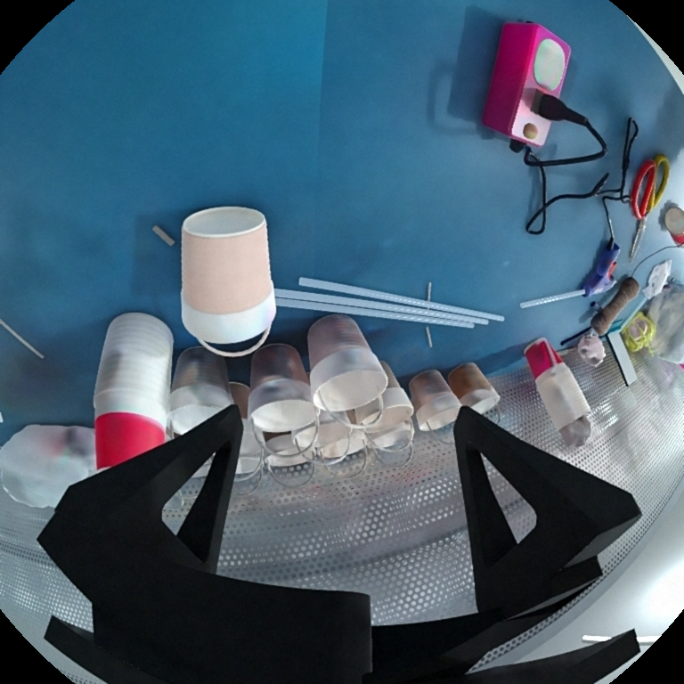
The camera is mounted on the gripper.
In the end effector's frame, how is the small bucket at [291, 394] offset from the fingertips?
Left by 5.2 cm, down by 9.0 cm, forward by 12.6 cm.
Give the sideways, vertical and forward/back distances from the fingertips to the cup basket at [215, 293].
Left by 8.3 cm, up by 2.5 cm, forward by 7.8 cm.
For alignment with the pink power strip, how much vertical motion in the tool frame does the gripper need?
Up by 17.7 cm.
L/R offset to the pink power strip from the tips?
Right by 11.9 cm.
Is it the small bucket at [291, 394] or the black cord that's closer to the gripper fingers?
The small bucket.
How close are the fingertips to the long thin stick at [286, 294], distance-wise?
17.1 cm.
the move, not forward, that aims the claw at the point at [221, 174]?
Left by 8.8 cm, up by 10.0 cm.
